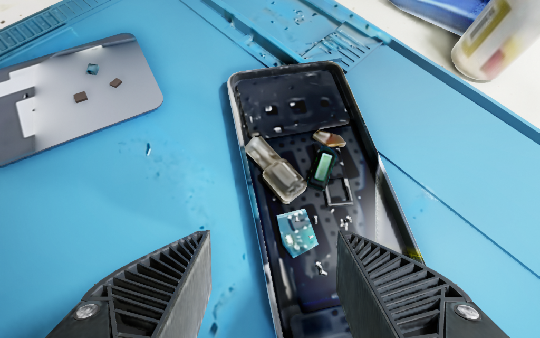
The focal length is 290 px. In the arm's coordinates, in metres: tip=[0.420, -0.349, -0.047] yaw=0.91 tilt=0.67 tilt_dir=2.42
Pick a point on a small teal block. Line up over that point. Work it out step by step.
Small teal block: at (297, 237)
Where the gripper would land: (281, 262)
Error right in the image ~ 0.009 m
Error up in the image ~ 0.012 m
Image right, in the arm's axes = (cos(yaw), sin(yaw)) = (cos(0.91), sin(0.91)) = (0.614, 0.790)
Image up, in the arm's axes = (-sin(yaw), cos(yaw)) = (-0.790, 0.614)
Move = error right * image right + error up * image up = 0.009 * (0.614, 0.790) + 0.012 * (-0.790, 0.614) = (-0.004, 0.014) m
New position = tip + move = (0.420, -0.349) + (-0.004, 0.014) = (0.416, -0.335) m
Distance to move = sqrt((-0.004)**2 + 0.014**2) = 0.015 m
Lined up already (within 0.02 m)? 0.015 < 0.02, so yes
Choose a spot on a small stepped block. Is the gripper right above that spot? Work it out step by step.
Small stepped block: at (275, 176)
Where the gripper would land: (281, 262)
Error right in the image ~ -0.004 m
Error up in the image ~ 0.044 m
Image right, in the arm's axes = (cos(yaw), sin(yaw)) = (cos(0.91), sin(0.91)) = (0.614, 0.790)
Image up, in the arm's axes = (-sin(yaw), cos(yaw)) = (-0.790, 0.614)
Move = error right * image right + error up * image up = -0.004 * (0.614, 0.790) + 0.044 * (-0.790, 0.614) = (-0.037, 0.024) m
New position = tip + move = (0.420, -0.349) + (-0.037, 0.024) = (0.383, -0.325) m
Distance to move = sqrt((-0.037)**2 + 0.024**2) = 0.044 m
Lined up (within 0.02 m)? 0.044 >= 0.02, so no
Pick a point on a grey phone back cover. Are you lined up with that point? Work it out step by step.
Grey phone back cover: at (40, 99)
Where the gripper would land: (281, 262)
Error right in the image ~ -0.146 m
Error up in the image ~ 0.094 m
Image right, in the arm's axes = (cos(yaw), sin(yaw)) = (cos(0.91), sin(0.91)) = (0.614, 0.790)
Image up, in the arm's axes = (-sin(yaw), cos(yaw)) = (-0.790, 0.614)
Move = error right * image right + error up * image up = -0.146 * (0.614, 0.790) + 0.094 * (-0.790, 0.614) = (-0.164, -0.058) m
New position = tip + move = (0.420, -0.349) + (-0.164, -0.058) = (0.256, -0.407) m
Distance to move = sqrt((-0.164)**2 + (-0.058)**2) = 0.174 m
Lined up (within 0.02 m)? 0.174 >= 0.02, so no
